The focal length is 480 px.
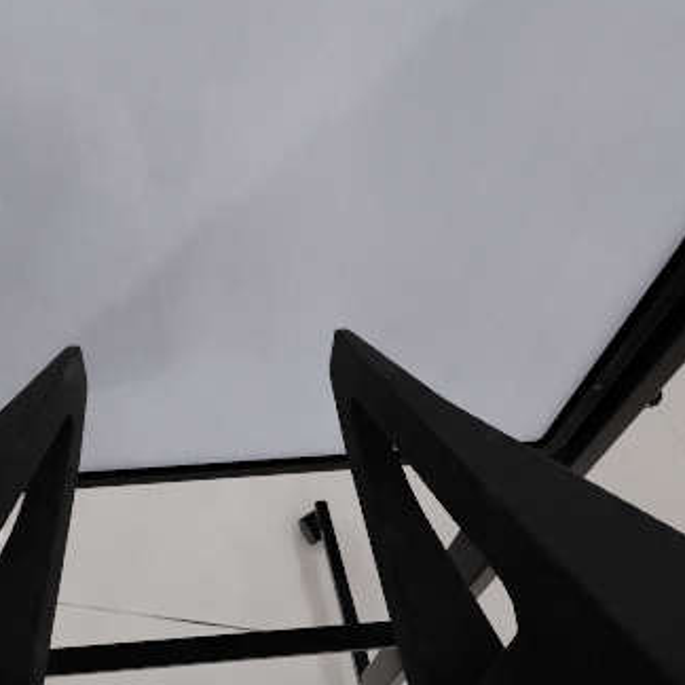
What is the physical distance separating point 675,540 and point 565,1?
18.5 centimetres

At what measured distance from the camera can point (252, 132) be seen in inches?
6.78

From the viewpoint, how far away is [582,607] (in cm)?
5.9

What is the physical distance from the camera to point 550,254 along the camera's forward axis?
0.912ft

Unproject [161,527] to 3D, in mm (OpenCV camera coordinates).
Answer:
(-442, 388, 1134)

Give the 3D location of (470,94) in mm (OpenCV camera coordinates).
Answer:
(46, -103, 192)

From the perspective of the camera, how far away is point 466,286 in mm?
279

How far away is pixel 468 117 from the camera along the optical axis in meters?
0.20

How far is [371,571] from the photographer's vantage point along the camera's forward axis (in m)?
1.22

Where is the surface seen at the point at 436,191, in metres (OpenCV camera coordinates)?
(0.036, -0.074, 0.224)

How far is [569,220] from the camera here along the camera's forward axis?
263 millimetres

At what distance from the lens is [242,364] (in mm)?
278

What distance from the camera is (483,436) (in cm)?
8.0
